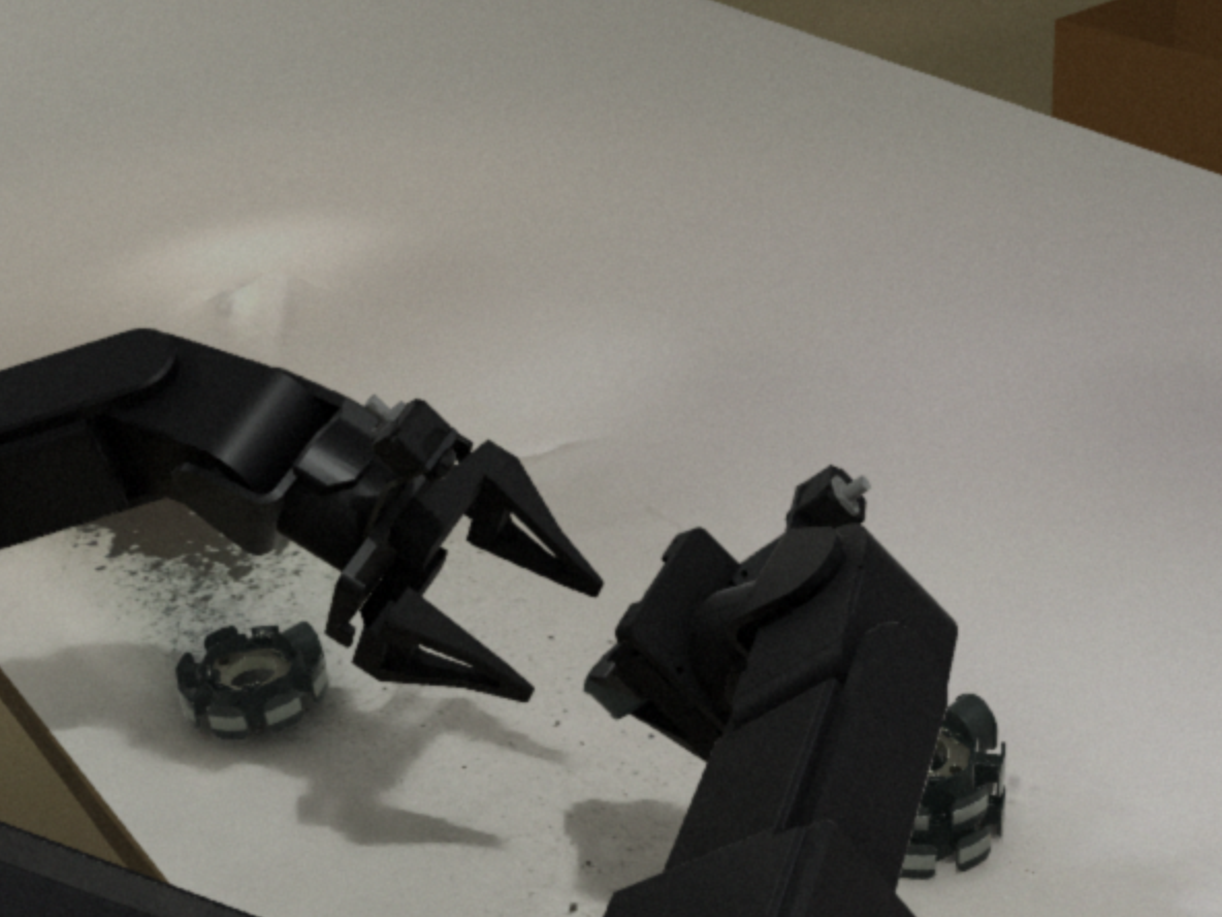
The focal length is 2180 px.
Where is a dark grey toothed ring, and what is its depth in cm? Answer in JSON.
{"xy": [275, 707], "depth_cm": 120.6}
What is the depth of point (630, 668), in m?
0.950
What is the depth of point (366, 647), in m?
1.026
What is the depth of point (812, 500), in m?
0.991
